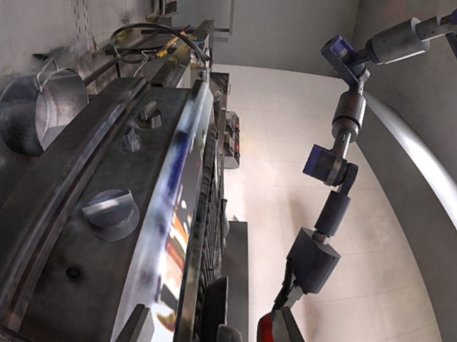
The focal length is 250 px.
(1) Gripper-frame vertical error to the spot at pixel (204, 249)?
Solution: down by 96 millimetres
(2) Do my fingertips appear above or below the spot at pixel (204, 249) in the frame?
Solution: below
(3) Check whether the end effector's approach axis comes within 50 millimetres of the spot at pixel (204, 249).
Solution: no
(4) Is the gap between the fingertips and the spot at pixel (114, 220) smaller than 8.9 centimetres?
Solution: no
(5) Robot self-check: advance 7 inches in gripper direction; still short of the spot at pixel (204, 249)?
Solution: yes
